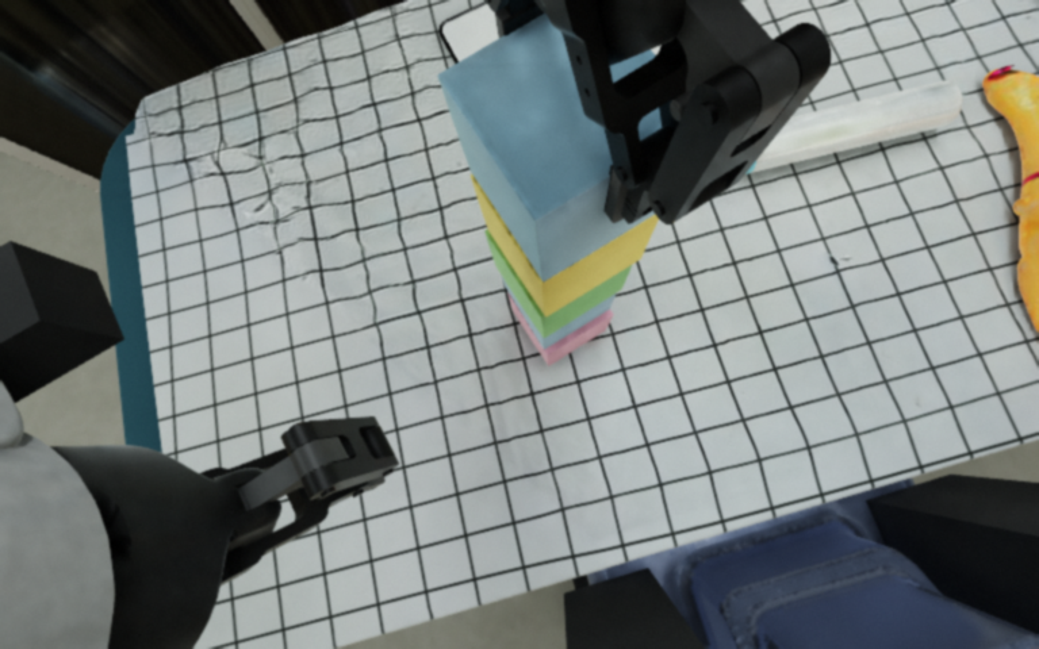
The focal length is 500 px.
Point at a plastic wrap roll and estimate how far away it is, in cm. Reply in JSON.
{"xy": [932, 106], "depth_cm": 50.3}
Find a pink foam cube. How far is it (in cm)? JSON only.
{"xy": [562, 348], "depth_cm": 45.7}
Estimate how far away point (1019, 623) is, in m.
0.567
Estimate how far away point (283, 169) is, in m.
0.587
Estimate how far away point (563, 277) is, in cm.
25.6
